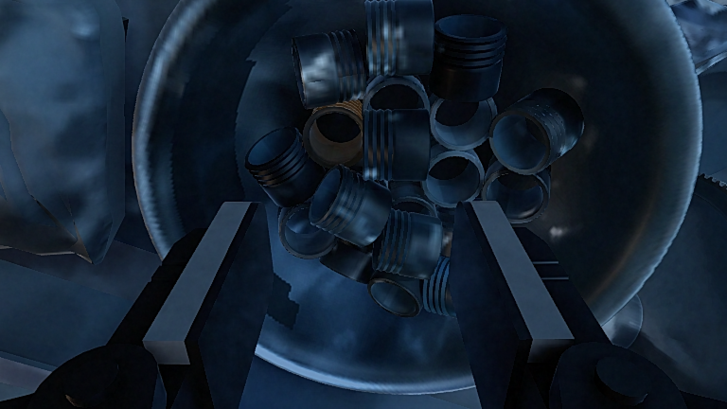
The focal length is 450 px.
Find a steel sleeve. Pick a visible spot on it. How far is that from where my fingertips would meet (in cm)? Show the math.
Where the fingertips would meet: pixel (360, 258), depth ~ 8.6 cm
Steel sleeve: pixel (390, 151), depth ~ 16.6 cm
Forward = object depth - fingertip depth = 16.6 - 8.6 = 8.0 cm
Right of the fingertips ~ 1.0 cm
Down from the fingertips ~ -3.0 cm
Total distance = sqrt(forward**2 + right**2 + down**2) = sqrt(8.0**2 + 1.0**2 + (-3.0)**2) = 8.6 cm
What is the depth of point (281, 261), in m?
0.228
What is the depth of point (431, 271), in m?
0.192
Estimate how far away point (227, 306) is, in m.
0.065
